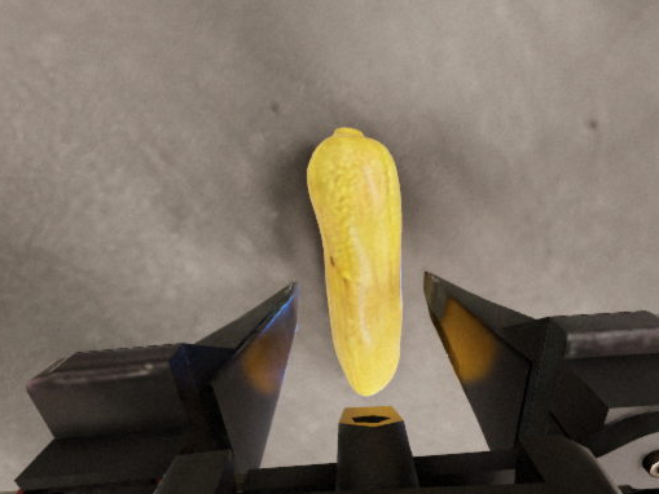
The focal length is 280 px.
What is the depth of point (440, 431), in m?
0.180
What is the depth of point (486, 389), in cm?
8.6
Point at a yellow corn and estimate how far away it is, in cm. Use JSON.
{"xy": [337, 184], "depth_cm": 10.9}
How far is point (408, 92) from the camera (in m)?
0.141
